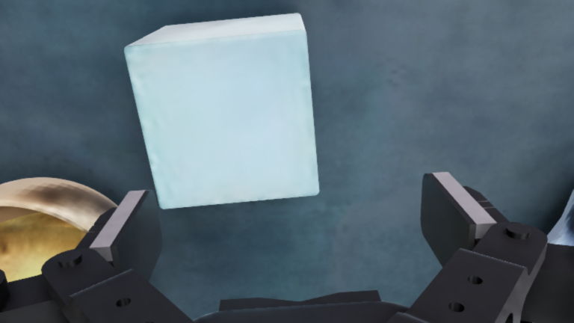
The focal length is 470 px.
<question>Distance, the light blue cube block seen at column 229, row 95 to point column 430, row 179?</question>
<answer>Somewhere around 0.087 m.</answer>
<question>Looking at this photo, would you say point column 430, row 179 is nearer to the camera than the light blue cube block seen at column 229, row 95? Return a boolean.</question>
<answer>true</answer>
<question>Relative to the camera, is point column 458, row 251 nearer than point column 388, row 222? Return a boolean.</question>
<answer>true</answer>
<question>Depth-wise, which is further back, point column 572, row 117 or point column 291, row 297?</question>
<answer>Looks like point column 291, row 297.</answer>
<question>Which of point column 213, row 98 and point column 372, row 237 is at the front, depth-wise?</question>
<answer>Point column 213, row 98 is closer.</answer>
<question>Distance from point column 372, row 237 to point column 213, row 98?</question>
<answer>I'd say 0.152 m.</answer>
